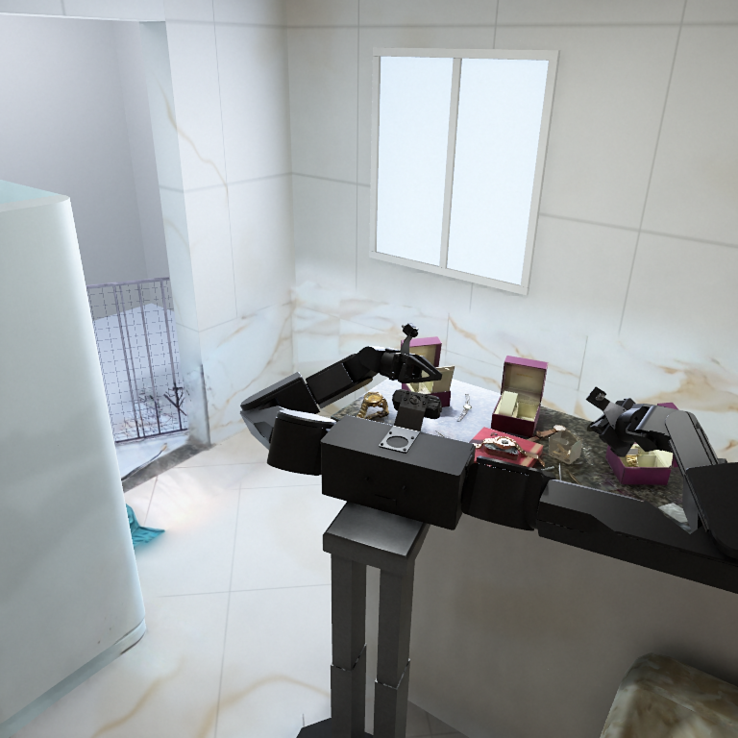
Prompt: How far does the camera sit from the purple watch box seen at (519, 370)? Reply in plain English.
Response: From the lens, the purple watch box seen at (519, 370) is about 6 feet away.

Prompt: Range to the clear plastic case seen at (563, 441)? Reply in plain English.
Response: The distance from the camera to the clear plastic case seen at (563, 441) comes out to 5 feet.

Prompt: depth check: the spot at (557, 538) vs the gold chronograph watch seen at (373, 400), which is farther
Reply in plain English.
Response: Of the spot at (557, 538) and the gold chronograph watch seen at (373, 400), the more remote from the camera is the gold chronograph watch seen at (373, 400).

